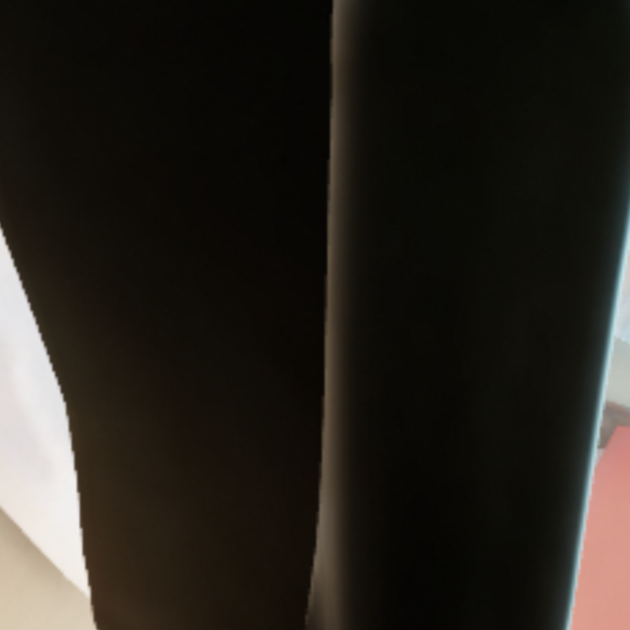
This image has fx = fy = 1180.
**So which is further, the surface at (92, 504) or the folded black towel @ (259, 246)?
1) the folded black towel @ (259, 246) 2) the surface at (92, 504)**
2)

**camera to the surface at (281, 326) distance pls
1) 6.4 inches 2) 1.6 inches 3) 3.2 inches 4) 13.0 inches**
1)

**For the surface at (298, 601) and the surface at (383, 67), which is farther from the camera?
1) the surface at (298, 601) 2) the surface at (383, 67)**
1)

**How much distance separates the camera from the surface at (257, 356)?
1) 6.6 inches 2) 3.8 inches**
1)

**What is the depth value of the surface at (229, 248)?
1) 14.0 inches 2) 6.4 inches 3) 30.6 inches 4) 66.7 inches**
2)

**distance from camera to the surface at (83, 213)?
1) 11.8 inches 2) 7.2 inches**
2)

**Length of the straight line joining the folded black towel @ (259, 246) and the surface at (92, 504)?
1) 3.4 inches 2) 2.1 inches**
1)

